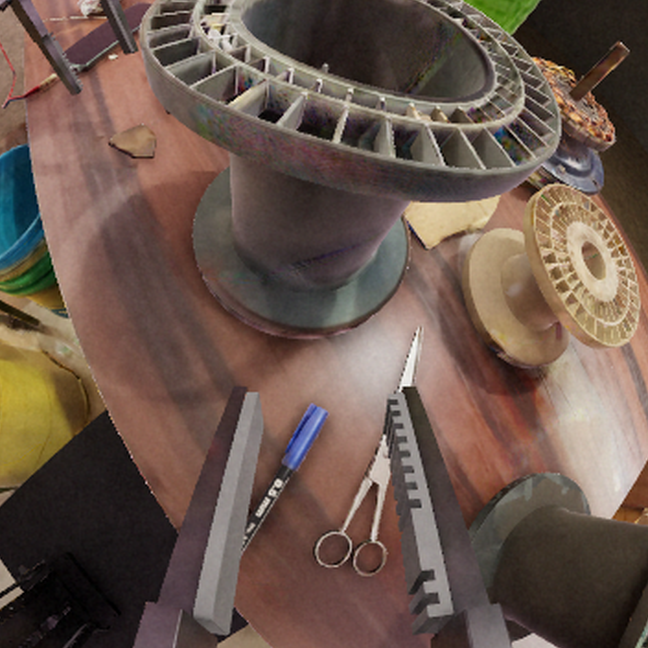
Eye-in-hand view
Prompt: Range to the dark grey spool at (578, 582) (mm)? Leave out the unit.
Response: 128

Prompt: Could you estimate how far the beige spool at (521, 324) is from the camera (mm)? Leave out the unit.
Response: 257

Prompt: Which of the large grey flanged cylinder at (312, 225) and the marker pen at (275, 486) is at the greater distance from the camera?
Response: marker pen

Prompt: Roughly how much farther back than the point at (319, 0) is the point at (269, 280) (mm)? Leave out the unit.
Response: 105

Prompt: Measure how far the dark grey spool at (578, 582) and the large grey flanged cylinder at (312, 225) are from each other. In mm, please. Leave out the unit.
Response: 244

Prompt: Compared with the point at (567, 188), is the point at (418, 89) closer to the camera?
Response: Yes.

